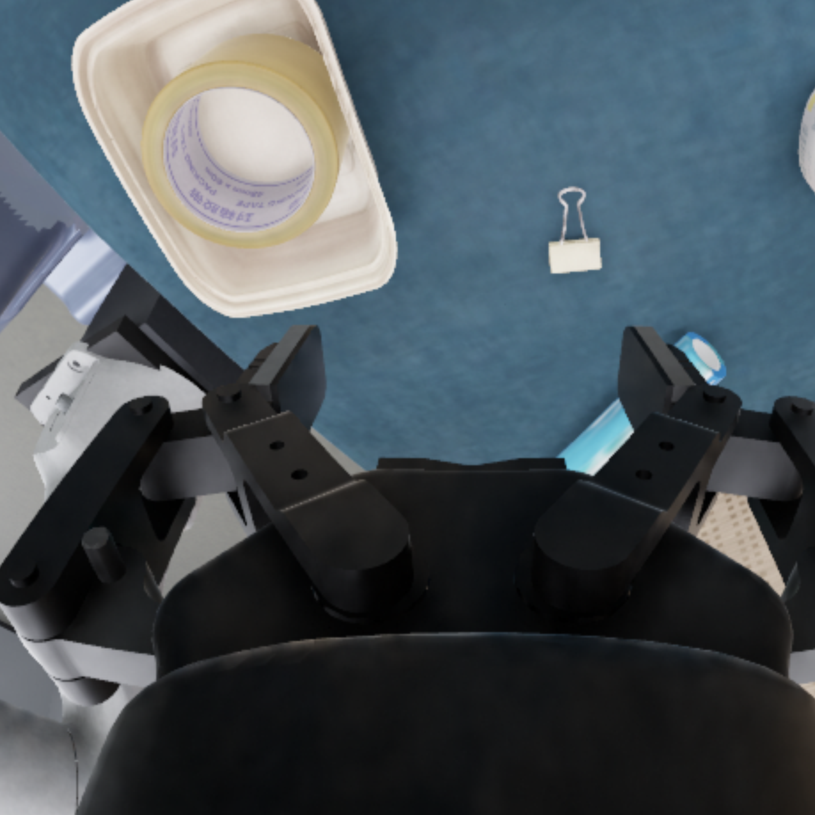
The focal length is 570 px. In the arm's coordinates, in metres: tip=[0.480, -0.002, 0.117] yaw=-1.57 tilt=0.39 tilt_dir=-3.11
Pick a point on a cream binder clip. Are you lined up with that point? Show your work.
Cream binder clip: pixel (558, 260)
Spot straight below the gripper: (467, 104)
Offset right in the picture ≈ 0.055 m
Offset up in the picture ≈ -0.097 m
Picture right, in the arm's axes = (cos(yaw), sin(yaw)) = (cos(-1.57), sin(-1.57)) = (0.001, -1.000)
Picture up, in the arm's axes = (-sin(yaw), cos(yaw)) = (1.000, 0.001)
Move = offset right × picture right + offset up × picture up = 0.055 × (0.001, -1.000) + (-0.097) × (1.000, 0.001) = (-0.097, -0.055) m
Target = tip + move = (0.480, -0.002) + (-0.097, -0.055) = (0.383, -0.057) m
Length of the move = √((-0.097)² + (-0.055)²) = 0.112 m
Lined up (within 0.02 m)? 0.112 ≥ 0.02, so no
